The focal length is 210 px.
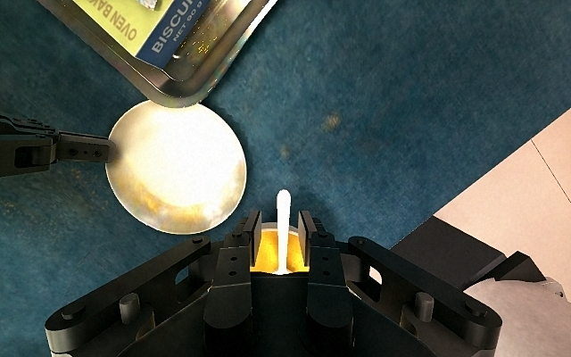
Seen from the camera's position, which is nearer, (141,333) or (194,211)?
(141,333)

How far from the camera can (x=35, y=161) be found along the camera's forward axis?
0.508 feet

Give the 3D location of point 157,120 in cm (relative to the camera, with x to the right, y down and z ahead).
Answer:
(-12.9, -5.9, 21.6)

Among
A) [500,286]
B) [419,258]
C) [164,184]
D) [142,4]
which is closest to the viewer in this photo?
[142,4]

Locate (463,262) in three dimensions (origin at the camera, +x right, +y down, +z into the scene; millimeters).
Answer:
(247, 117, 298)

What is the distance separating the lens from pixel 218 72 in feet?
0.642

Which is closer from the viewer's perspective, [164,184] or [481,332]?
[481,332]

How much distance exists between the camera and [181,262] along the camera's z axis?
3.55 inches

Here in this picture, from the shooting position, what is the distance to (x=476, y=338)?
0.061 metres

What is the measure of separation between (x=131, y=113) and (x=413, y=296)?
0.256 m

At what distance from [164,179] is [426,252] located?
39.6 centimetres

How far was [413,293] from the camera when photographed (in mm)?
77

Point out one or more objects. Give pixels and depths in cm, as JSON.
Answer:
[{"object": "white spoon", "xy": [284, 229], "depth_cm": 18.5}, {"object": "round plate", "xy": [202, 165], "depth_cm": 22.8}]

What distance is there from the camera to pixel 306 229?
4.83 inches

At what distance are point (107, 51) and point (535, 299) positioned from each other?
0.507 meters

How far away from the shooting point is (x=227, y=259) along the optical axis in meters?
0.082

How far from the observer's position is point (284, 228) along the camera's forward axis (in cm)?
18.5

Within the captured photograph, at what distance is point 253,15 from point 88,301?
0.726 ft
